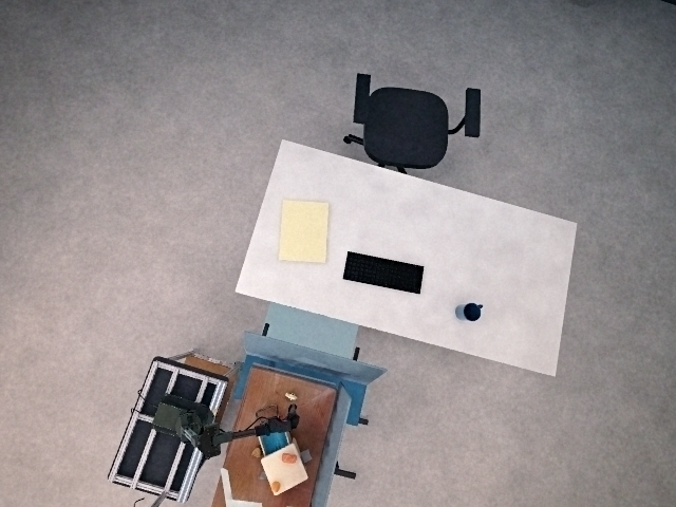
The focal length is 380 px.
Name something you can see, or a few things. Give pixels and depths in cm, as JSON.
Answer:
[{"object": "keyboard", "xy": [386, 269], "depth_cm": 171.6}, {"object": "mug", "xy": [471, 313], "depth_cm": 172.7}]

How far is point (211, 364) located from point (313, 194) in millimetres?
1133

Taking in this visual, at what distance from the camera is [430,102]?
7.118 ft

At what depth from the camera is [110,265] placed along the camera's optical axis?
231.9 cm

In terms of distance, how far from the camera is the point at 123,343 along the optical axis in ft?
7.38

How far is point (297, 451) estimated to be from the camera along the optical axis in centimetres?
153.1

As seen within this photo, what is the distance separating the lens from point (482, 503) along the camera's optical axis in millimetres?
2285

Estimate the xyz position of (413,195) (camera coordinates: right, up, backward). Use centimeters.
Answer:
(36.1, 27.5, -180.9)

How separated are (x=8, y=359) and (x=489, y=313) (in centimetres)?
265.5

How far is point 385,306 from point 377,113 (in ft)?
3.65

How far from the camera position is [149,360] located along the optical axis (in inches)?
88.52

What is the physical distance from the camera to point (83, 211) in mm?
2359

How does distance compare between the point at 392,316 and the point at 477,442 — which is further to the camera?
the point at 477,442

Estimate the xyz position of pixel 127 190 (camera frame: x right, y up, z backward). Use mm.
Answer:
(-1340, 400, -2406)

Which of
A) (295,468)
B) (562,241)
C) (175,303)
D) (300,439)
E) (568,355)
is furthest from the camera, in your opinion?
(568,355)

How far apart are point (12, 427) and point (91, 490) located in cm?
57.2

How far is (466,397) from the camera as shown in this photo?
2382 mm
